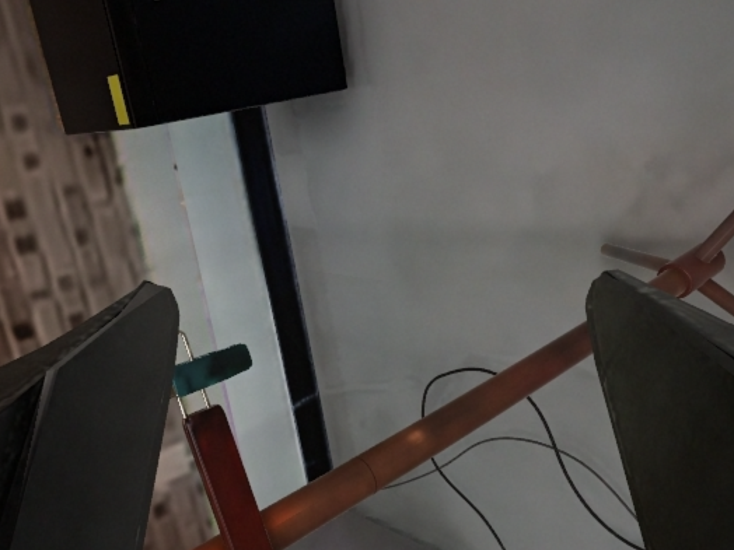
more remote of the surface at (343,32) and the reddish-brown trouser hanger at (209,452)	the surface at (343,32)
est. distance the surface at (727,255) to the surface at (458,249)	1.7 feet
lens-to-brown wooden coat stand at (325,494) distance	1.7 feet
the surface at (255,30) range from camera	4.3 feet
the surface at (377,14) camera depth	4.5 feet
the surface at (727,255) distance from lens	3.3 feet
